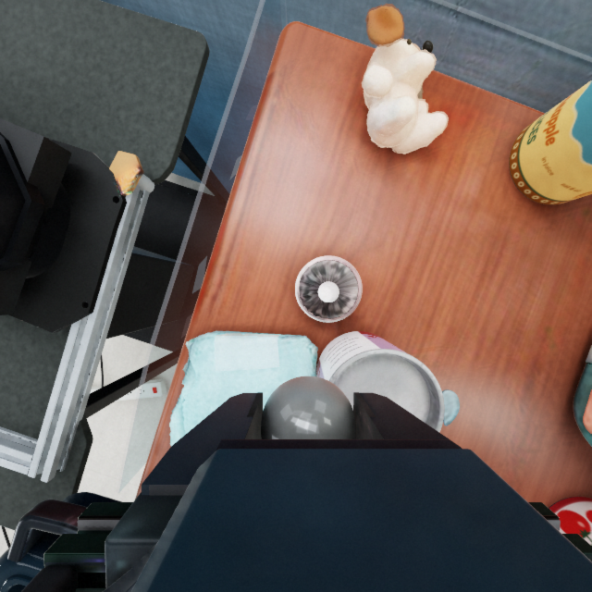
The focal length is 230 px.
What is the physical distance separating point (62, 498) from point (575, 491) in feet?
1.488

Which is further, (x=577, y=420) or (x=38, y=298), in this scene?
(x=38, y=298)

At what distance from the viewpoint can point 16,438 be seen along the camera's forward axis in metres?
0.228

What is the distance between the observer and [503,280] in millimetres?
176

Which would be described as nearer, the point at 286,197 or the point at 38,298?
the point at 286,197

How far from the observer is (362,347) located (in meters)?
0.135

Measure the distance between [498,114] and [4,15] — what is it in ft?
1.450

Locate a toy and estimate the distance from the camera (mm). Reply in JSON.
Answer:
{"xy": [392, 104], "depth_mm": 135}

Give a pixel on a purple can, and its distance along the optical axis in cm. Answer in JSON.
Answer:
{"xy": [329, 363], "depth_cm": 14.6}

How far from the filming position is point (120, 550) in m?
0.037

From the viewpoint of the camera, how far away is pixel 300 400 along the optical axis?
78mm

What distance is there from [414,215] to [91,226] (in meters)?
0.267

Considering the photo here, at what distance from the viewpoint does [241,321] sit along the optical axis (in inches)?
7.15

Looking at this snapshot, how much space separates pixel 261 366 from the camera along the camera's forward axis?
172 millimetres

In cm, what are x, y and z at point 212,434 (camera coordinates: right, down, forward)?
(-2.2, 3.6, 6.0)

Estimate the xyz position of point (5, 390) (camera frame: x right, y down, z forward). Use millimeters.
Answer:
(-286, 93, 229)

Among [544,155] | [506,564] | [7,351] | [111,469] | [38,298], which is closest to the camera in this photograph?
[506,564]

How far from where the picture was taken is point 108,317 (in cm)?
22.3

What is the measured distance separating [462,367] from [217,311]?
19.4cm
